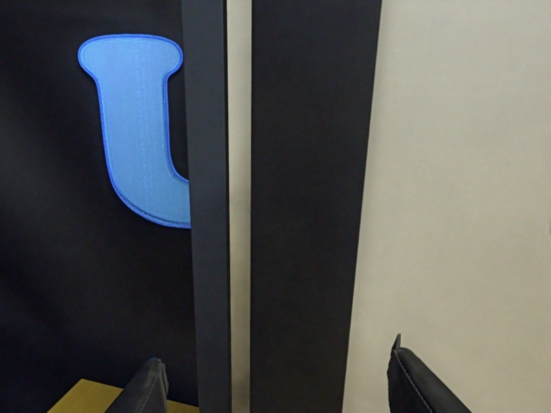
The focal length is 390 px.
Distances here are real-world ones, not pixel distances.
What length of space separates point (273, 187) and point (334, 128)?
0.073 feet

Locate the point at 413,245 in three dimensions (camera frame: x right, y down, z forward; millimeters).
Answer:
(48, 14, 134)

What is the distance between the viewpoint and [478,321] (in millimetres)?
136

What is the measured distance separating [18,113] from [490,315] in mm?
709

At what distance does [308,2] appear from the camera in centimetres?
8.8

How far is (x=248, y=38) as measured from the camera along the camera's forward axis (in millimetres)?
128

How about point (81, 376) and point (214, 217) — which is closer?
point (214, 217)

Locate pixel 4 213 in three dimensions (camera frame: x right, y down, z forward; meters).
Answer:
(-0.483, 0.013, 0.680)

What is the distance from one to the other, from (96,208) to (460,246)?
642mm

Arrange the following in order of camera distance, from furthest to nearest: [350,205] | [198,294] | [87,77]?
[87,77]
[198,294]
[350,205]

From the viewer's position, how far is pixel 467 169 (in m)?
0.123

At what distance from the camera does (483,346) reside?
139mm

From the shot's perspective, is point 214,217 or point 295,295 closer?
point 295,295

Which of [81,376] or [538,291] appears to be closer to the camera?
[538,291]

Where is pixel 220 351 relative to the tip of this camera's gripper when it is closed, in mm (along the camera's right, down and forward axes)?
(-25, 23, 72)

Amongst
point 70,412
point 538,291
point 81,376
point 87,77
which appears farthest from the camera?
point 81,376

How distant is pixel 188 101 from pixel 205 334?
0.325ft

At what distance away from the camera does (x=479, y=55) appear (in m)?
0.113

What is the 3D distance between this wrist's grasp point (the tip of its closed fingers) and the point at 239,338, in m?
0.070

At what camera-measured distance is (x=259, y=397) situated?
0.126 m

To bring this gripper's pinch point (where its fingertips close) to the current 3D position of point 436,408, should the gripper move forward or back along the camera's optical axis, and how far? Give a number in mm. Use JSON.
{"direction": "back", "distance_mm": 25}

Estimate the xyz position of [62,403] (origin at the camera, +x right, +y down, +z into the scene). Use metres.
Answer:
(-0.386, 0.358, 0.694)

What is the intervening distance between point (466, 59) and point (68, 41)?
0.621 metres

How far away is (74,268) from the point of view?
0.733 meters

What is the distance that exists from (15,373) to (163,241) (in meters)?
0.603

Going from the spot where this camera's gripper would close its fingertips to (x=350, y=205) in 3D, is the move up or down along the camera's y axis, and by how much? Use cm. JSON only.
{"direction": "up", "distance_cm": 4.2}

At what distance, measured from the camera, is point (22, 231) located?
697mm
